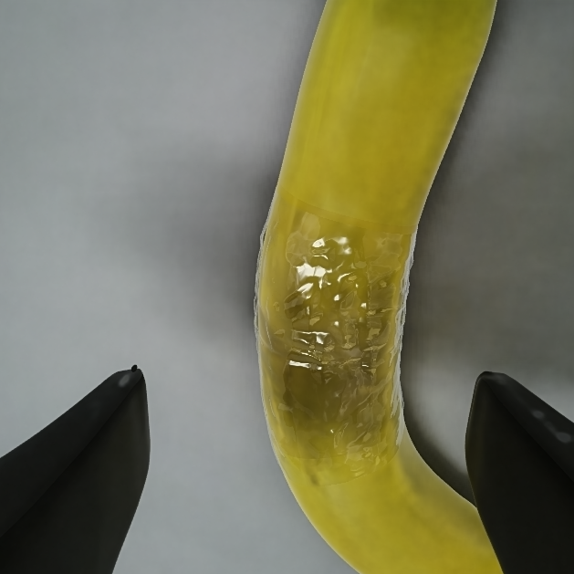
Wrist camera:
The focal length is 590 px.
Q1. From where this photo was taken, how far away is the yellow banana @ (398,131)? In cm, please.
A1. 11.1 cm

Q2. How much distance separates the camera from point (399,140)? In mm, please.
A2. 112 mm

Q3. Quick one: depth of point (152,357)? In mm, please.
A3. 190 mm

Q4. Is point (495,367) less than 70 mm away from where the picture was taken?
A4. No

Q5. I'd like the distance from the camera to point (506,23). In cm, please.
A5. 12.9 cm

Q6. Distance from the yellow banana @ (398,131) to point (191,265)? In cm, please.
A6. 8.2 cm

